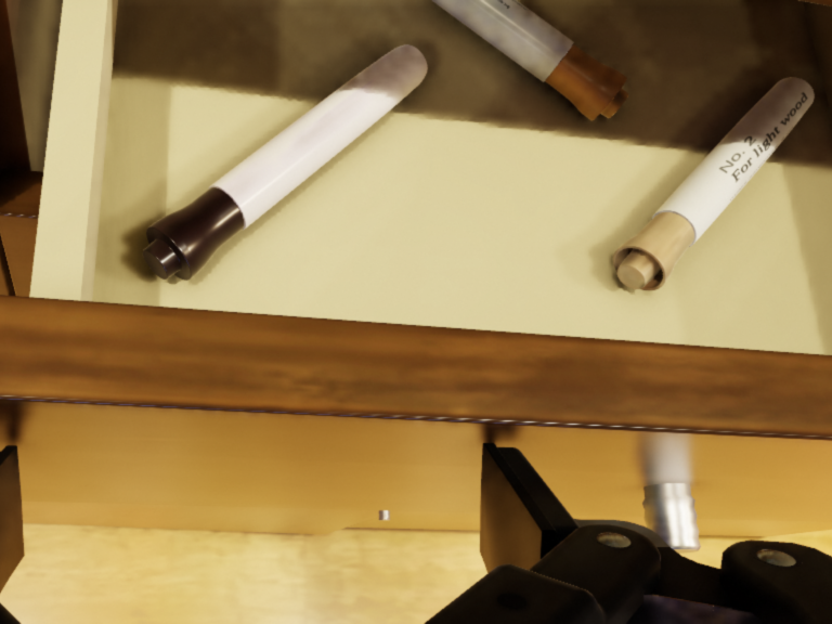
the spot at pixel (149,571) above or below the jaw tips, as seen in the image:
below
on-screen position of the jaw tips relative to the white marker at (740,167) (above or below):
below
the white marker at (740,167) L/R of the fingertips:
right
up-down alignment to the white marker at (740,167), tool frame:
up 5.9 centimeters
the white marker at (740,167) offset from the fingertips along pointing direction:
13.7 centimeters
